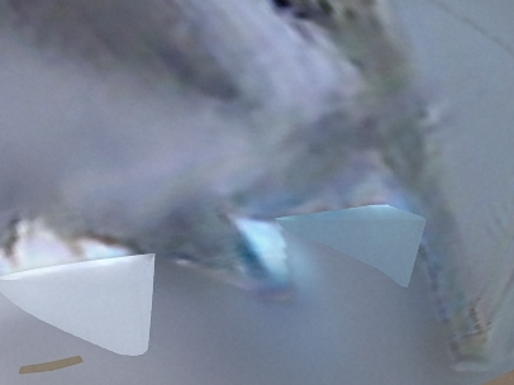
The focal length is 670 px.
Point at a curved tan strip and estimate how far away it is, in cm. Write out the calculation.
Pixel: (32, 369)
Endpoints: (19, 371), (83, 359)
Size in the image = sqrt((83 - 19)^2 + (371 - 359)^2) = 65 px
Physical size: about 1.9 cm
Distance = focal length * physical size / size in the image = 670 * 1.9 / 65 = 19.6 cm
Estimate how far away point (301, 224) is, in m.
0.211
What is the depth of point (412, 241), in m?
0.213
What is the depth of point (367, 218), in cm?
21.0
